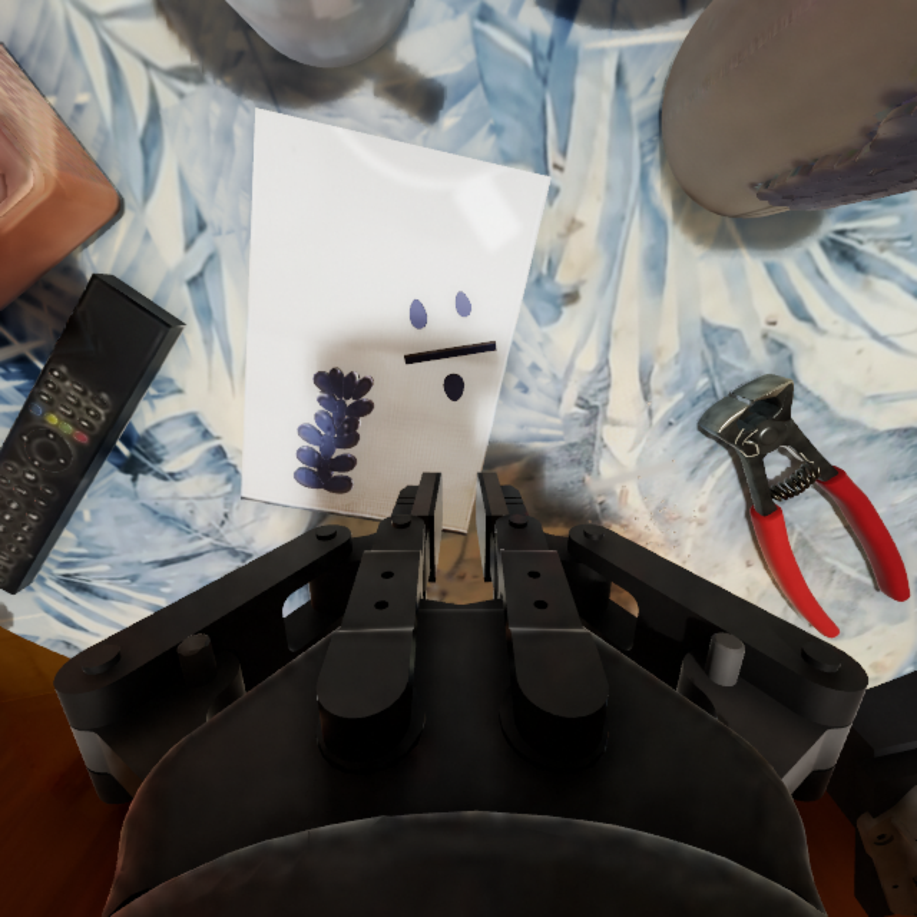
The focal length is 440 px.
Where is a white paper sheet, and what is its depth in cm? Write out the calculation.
Location: (367, 215)
Endpoints: (317, 511), (403, 141)
Apparent size = √((403 − 317)² + (511 − 141)²) = 380 px
Real size ≈ 21.1 cm
Distance from the camera = focal length × real size / apparent size = 440 × 21.1 / 380 = 24.4 cm
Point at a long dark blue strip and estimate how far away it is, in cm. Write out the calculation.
Location: (466, 351)
Endpoints: (404, 360), (495, 345)
Apparent size = √((495 − 404)² + (360 − 345)²) = 92 px
Real size ≈ 5.2 cm
Distance from the camera = focal length × real size / apparent size = 440 × 5.2 / 92 = 24.9 cm
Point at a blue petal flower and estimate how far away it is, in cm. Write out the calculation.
Location: (310, 456)
Endpoints: (317, 488), (346, 374)
Apparent size = √((346 − 317)² + (488 − 374)²) = 118 px
Real size ≈ 7.4 cm
Distance from the camera = focal length × real size / apparent size = 440 × 7.4 / 118 = 27.6 cm
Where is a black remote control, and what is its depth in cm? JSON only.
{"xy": [96, 333], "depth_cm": 22.9}
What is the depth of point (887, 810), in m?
0.370
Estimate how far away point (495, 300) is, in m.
0.240
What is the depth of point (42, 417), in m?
0.244
